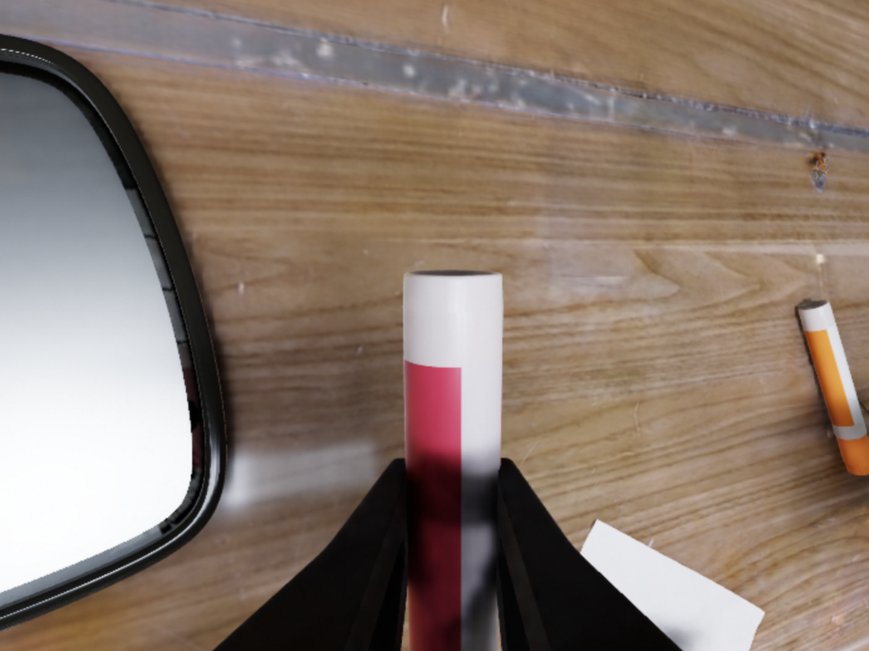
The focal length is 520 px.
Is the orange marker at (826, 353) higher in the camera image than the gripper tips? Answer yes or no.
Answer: Yes.
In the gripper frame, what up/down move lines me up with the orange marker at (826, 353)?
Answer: Down: 10.1 centimetres.
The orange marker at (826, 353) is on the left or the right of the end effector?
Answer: right
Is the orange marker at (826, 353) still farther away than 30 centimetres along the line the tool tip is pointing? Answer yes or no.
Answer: No.
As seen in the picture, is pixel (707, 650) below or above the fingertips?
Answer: Below.
